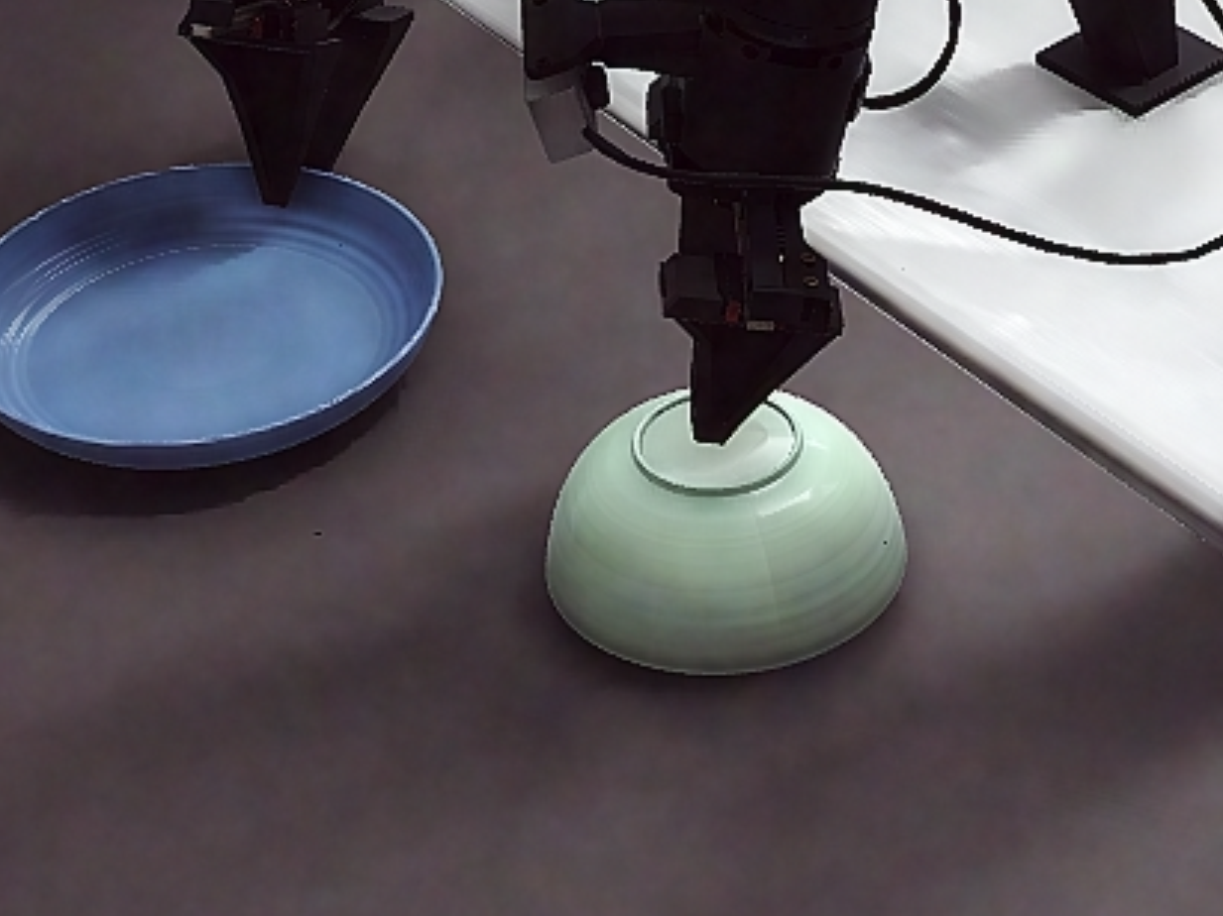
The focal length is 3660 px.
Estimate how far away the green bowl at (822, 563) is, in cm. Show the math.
True size ≈ 13.0 cm
Edge pixels: (550, 532), (904, 532)
Size in pixels = 904 - 550 = 354 px
Depth = focal length × true size / size in pixels = 3660 × 13.0 / 354 = 134.4 cm
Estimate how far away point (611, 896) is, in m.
1.230
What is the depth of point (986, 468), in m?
1.405
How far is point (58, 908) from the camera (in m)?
1.235
